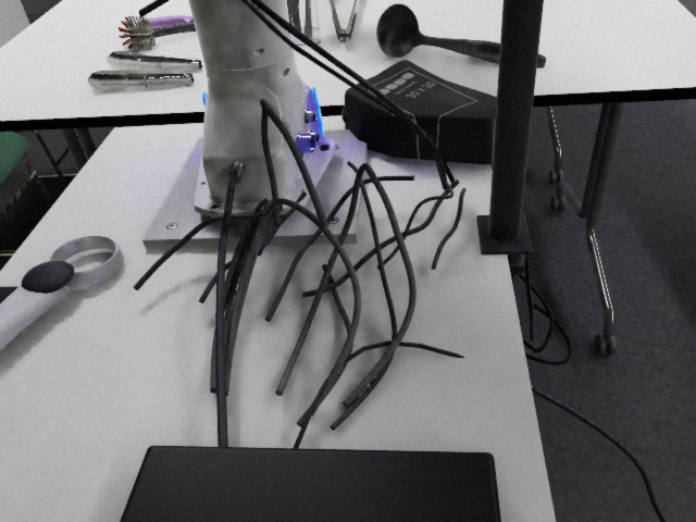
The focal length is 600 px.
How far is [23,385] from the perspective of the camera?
1.920ft

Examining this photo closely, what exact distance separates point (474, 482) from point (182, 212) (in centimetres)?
50.2

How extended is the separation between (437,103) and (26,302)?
21.66 inches

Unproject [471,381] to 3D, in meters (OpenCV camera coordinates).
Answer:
(0.110, 0.107, 0.537)

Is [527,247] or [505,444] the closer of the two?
[505,444]

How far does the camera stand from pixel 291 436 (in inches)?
20.12

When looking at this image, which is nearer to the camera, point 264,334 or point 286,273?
point 264,334

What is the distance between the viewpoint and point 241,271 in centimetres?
63.9

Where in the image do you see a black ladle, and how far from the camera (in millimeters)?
(394, 26), 1169 millimeters

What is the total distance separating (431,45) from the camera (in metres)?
1.143

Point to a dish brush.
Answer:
(141, 40)

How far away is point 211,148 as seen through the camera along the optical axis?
707 millimetres

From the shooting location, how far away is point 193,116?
3.481ft

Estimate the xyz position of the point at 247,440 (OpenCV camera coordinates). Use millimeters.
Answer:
(-86, 153, 512)

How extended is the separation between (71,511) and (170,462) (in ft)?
0.314

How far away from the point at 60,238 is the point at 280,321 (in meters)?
0.348

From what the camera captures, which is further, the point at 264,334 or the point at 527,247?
the point at 527,247

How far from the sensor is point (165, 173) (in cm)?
87.2

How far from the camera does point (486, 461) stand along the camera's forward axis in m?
0.437
